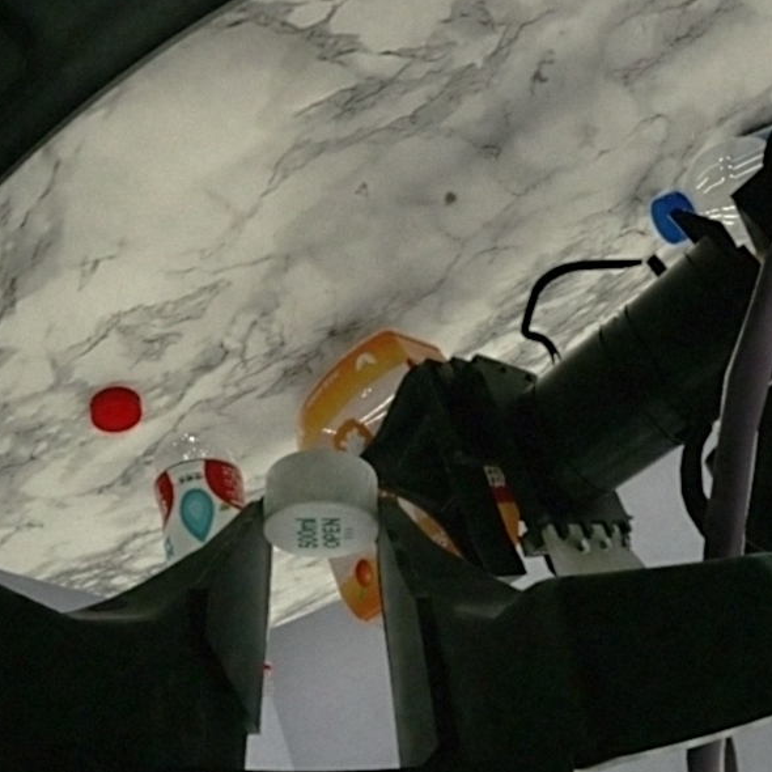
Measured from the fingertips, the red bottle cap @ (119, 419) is 0.207 meters away.
